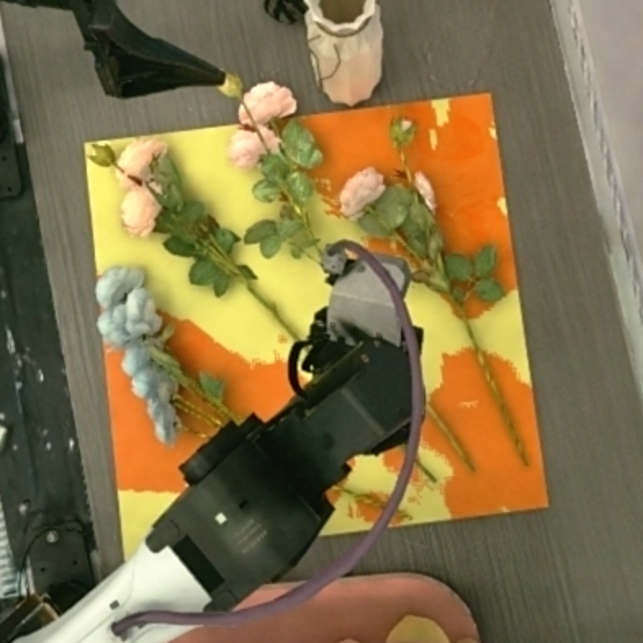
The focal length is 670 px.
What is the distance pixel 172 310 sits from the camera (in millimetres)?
868

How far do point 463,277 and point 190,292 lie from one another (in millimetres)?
344

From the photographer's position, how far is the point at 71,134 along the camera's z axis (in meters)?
0.869

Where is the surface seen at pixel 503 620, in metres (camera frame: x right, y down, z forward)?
(0.225, 0.364, 0.860)

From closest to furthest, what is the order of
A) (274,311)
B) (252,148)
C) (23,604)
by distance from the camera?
(23,604), (252,148), (274,311)

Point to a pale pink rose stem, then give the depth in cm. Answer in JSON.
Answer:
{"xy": [406, 216], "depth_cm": 82.7}

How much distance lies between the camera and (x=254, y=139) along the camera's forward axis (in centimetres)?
79.5

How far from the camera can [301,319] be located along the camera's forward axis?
858 mm

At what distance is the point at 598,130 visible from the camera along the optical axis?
0.843 metres

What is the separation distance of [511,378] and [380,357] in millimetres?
462

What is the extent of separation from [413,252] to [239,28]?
0.371 meters

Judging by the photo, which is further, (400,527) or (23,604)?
(400,527)

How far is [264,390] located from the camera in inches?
34.05

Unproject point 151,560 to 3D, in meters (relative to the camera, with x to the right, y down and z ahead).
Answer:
(-0.096, 0.134, 0.409)

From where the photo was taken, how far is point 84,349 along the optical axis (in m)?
0.880

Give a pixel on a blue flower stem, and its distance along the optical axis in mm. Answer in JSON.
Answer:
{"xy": [144, 359], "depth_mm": 824}

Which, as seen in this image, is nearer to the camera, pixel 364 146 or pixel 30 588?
pixel 364 146

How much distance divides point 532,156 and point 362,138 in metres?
0.220

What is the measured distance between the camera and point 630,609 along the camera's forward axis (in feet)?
2.784

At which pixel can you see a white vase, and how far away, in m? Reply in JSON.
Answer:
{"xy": [332, 44], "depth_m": 0.650}
